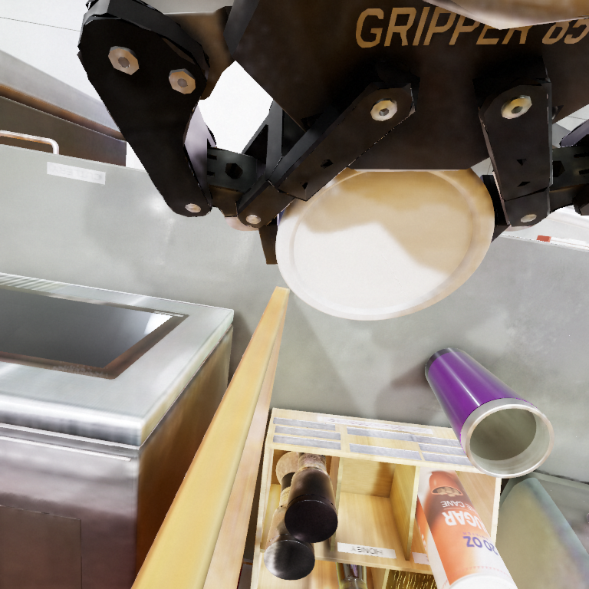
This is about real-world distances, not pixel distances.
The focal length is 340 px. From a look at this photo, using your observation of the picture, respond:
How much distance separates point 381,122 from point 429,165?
2.9cm

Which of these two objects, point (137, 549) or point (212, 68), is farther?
point (137, 549)

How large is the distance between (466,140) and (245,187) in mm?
64

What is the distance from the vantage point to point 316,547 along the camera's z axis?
0.443 metres

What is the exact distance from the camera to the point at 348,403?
1.665ft

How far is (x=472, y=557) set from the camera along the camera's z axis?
0.354m

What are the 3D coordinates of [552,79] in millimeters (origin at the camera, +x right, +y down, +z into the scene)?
(51, -43, 68)

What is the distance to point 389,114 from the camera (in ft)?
0.218

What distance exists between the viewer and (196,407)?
34.1 centimetres

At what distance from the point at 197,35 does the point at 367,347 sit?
1.491ft

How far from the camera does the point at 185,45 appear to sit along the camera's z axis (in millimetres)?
60

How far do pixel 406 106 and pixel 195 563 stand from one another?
13.6 centimetres

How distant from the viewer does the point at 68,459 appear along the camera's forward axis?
0.725ft

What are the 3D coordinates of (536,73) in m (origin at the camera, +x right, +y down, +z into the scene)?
(0.043, -0.040, 0.061)

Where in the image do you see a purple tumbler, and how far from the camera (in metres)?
(497, 420), 0.401 metres

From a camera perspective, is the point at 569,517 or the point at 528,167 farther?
the point at 569,517

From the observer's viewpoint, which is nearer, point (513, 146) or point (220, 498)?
point (513, 146)

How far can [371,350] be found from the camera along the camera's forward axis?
19.09 inches
